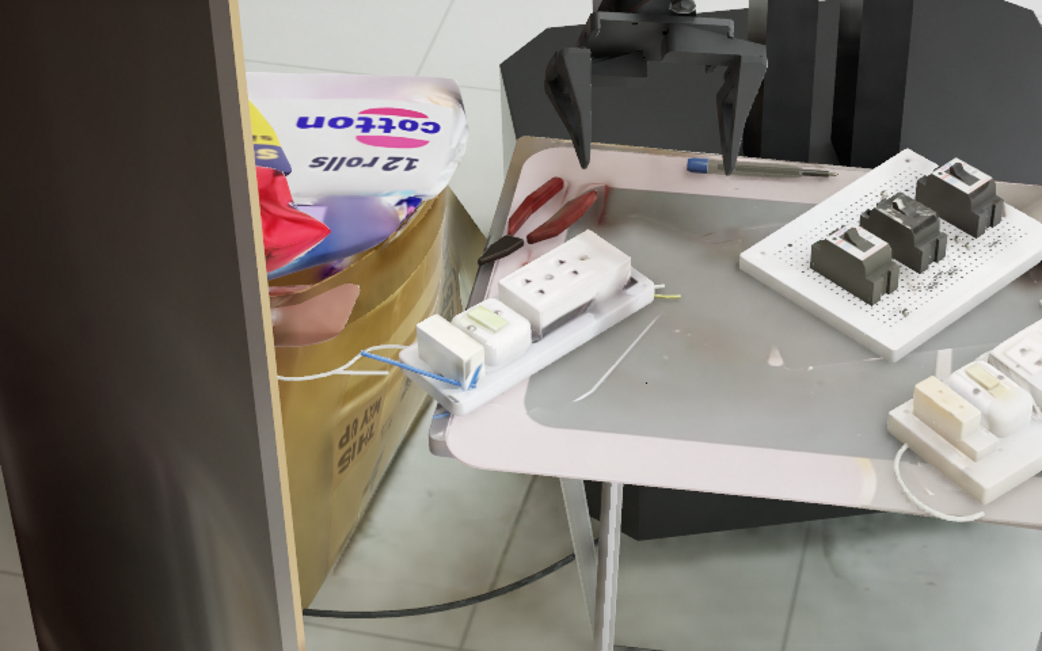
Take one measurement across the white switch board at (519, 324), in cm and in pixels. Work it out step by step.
Actual span ≈ 7.4 cm
Opposite edges: (497, 283), (542, 367)
Apparent span = sqrt((542 - 497)^2 + (367 - 283)^2) = 95 px
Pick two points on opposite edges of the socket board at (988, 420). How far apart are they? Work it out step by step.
Actual span ≈ 9.6 cm
Opposite edges: (960, 367), (1020, 482)
Apparent span = sqrt((1020 - 960)^2 + (482 - 367)^2) = 130 px
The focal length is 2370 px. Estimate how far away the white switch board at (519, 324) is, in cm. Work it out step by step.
Depth = focal length * actual span / apparent span = 2370 * 7.4 / 95 = 184.6 cm
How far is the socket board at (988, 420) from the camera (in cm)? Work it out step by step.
Depth = focal length * actual span / apparent span = 2370 * 9.6 / 130 = 175.0 cm
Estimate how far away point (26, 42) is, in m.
1.475
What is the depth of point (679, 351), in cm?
179.5
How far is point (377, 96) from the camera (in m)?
2.210
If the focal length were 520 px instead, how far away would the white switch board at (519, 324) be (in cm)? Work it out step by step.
Depth = focal length * actual span / apparent span = 520 * 7.4 / 95 = 40.5 cm
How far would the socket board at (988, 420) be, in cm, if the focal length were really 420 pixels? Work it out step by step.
Depth = focal length * actual span / apparent span = 420 * 9.6 / 130 = 31.0 cm
